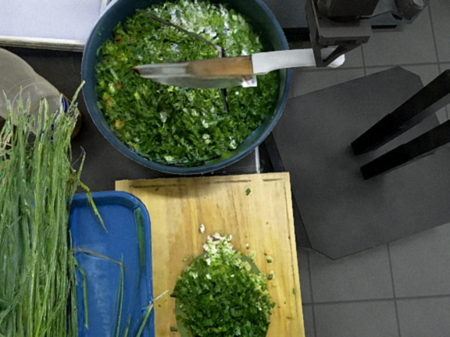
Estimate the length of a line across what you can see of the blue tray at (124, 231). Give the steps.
Physical size ≈ 9.6 cm
Edges: (82, 268), (152, 262)
Size in the image = √((152 − 82)² + (268 − 262)²) = 70 px
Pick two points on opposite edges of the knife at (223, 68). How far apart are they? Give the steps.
Physical size ≈ 4.5 cm
Edges: (222, 57), (225, 87)
Size in the image = √((225 − 222)² + (87 − 57)²) = 30 px
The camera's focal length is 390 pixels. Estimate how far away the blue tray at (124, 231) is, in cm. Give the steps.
Distance = focal length × physical size ÷ size in the image = 390 × 9.6 ÷ 70 = 53.5 cm
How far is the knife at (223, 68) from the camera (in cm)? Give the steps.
Distance = focal length × physical size ÷ size in the image = 390 × 4.5 ÷ 30 = 58.5 cm
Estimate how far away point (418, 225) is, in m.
1.379
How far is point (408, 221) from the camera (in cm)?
138.2
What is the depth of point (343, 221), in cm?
138.3
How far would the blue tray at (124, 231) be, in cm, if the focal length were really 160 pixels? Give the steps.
Distance = focal length × physical size ÷ size in the image = 160 × 9.6 ÷ 70 = 21.9 cm
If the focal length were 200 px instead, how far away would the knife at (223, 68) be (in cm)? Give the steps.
Distance = focal length × physical size ÷ size in the image = 200 × 4.5 ÷ 30 = 30.0 cm
